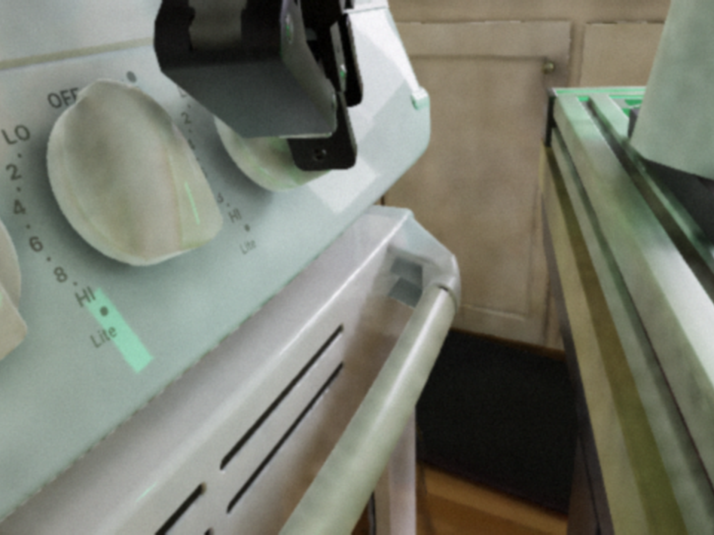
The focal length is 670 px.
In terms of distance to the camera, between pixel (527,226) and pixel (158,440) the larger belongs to pixel (527,226).
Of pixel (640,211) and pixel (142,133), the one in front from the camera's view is pixel (142,133).
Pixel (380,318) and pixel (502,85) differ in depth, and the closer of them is pixel (380,318).
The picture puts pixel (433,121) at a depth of 163.4 centimeters.
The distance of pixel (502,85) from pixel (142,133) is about 145.4 centimeters.
